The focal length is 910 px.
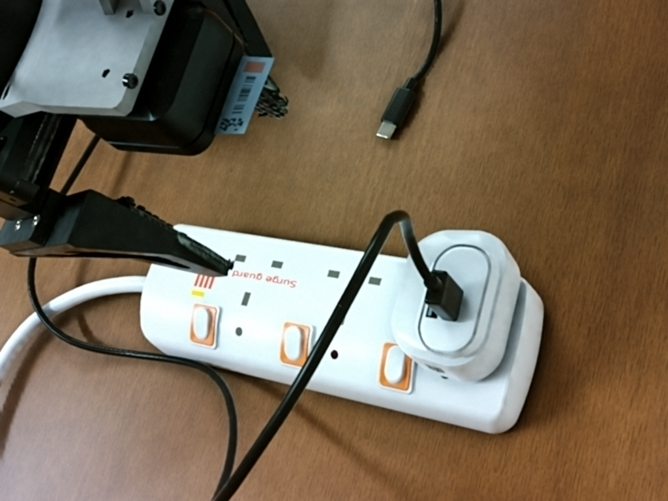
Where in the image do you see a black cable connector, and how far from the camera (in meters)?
[389, 117], 0.483 meters

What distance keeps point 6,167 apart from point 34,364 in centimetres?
26.2

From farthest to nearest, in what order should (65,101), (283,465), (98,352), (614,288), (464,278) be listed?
(98,352) → (283,465) → (614,288) → (464,278) → (65,101)

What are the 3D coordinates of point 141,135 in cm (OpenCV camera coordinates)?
(-5.7, -3.4, 26.9)

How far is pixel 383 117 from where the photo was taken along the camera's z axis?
0.485m

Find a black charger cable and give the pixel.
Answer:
(400,216)

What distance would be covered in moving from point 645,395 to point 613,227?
0.258 feet

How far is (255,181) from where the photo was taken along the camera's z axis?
51.3 centimetres

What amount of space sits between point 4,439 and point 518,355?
302mm

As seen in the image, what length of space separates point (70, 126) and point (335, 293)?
156mm

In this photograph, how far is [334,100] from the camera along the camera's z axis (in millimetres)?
511

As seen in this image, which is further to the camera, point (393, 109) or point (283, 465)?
point (393, 109)

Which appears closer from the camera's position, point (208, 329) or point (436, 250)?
point (436, 250)

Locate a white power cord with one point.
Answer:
(128, 281)

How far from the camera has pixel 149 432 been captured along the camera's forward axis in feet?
1.570

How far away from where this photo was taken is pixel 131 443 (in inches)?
18.92

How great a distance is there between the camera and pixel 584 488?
381 millimetres

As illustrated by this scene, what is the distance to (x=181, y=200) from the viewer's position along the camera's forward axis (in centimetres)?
53.0

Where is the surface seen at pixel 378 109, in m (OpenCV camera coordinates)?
(0.024, -0.076, 0.497)

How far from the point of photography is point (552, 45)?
18.40 inches

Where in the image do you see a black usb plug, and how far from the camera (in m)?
(448,306), 0.354 m
